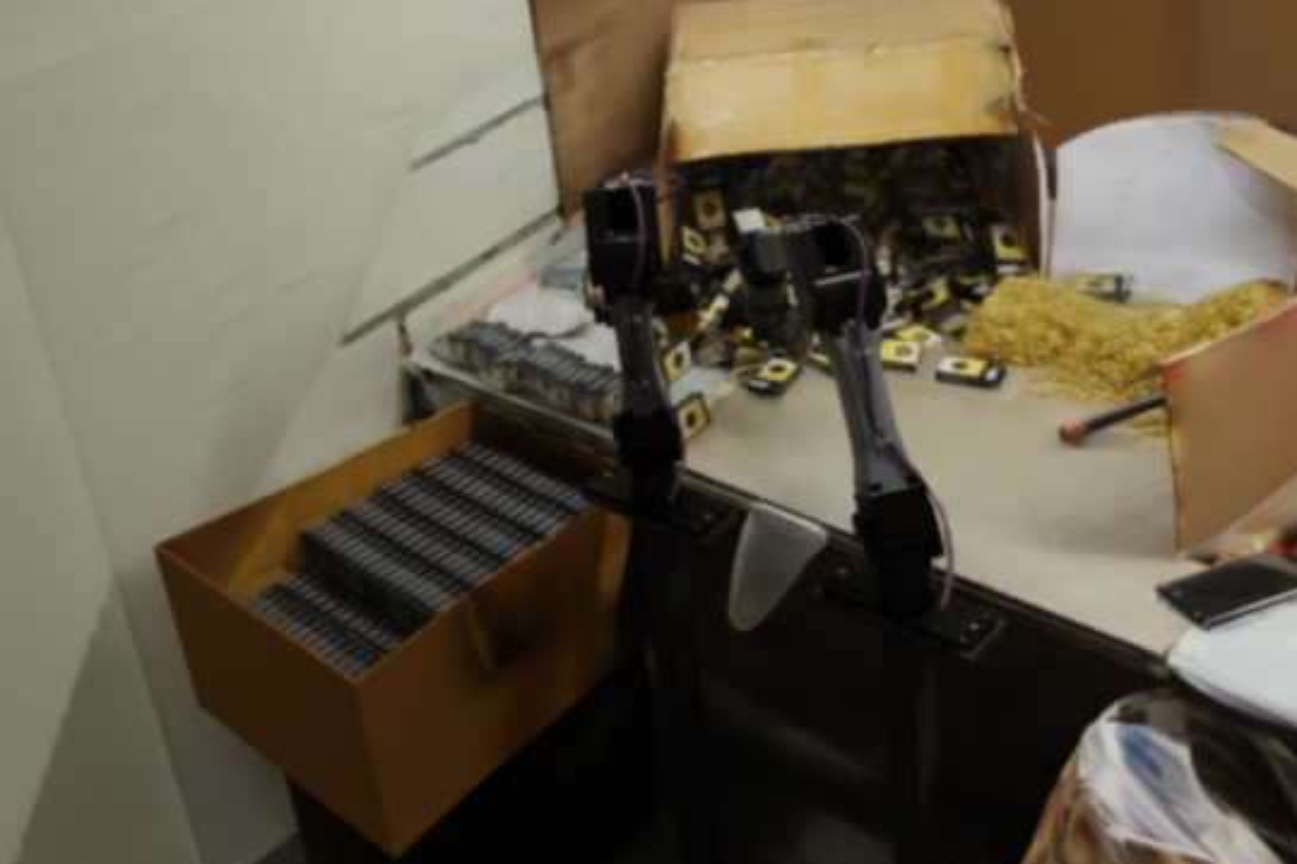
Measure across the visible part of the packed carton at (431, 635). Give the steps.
True size: about 51.3 cm
Opposite edges: (349, 456), (493, 769)
Apparent size = sqrt((493 - 349)^2 + (769 - 456)^2) = 345 px
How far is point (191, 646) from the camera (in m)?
2.33
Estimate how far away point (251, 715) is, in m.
2.27
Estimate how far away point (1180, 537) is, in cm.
188.2
